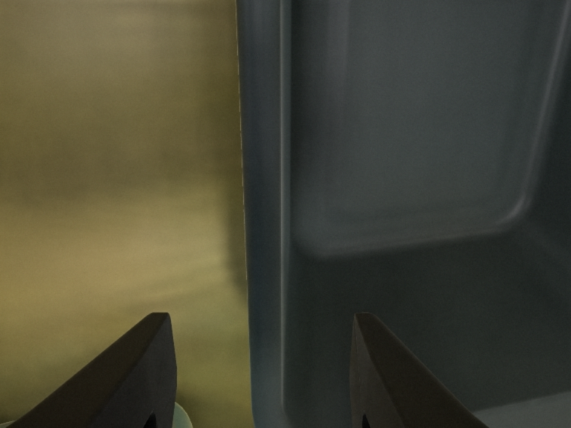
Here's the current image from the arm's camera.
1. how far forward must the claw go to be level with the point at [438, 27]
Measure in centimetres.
9.3 cm.
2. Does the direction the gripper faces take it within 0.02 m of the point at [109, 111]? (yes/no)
No.
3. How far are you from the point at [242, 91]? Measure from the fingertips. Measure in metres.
0.041 m.
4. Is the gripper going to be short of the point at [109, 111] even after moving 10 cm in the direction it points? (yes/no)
No.
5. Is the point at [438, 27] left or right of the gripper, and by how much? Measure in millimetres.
Right: 45 mm.
